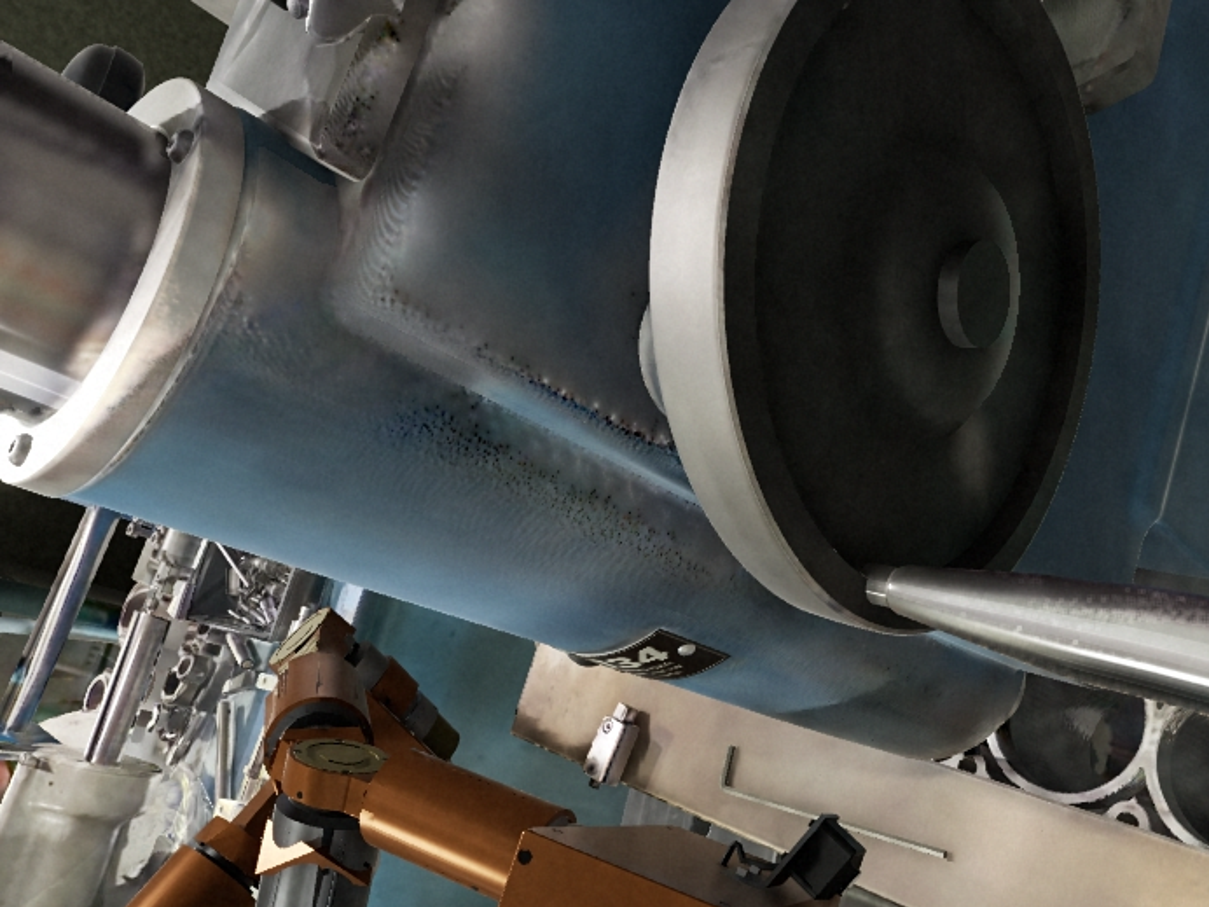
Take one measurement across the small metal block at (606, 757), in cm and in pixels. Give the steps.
True size ≈ 5.7 cm
Opposite edges: (595, 788), (628, 704)
Size in the image = sqrt((628 - 595)^2 + (788 - 704)^2) = 90 px
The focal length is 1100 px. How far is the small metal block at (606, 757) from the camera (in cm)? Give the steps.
Distance = focal length * true size / size in the image = 1100 * 5.7 / 90 = 69.7 cm
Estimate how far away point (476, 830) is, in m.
0.44
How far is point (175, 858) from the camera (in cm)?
72.3
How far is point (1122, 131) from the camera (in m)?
0.38
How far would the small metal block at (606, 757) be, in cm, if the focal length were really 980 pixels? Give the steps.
Distance = focal length * true size / size in the image = 980 * 5.7 / 90 = 62.1 cm
